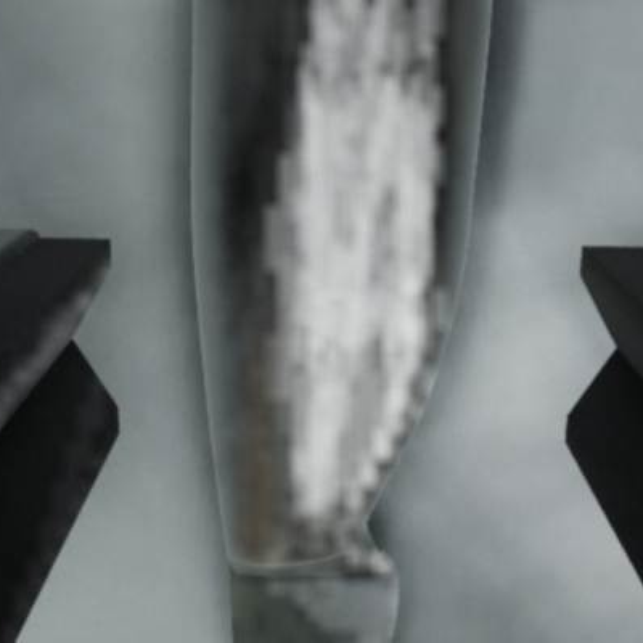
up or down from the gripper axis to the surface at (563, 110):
up
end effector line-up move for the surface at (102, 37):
left 3 cm, then up 3 cm
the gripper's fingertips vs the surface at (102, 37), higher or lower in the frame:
lower
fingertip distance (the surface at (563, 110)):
4 cm
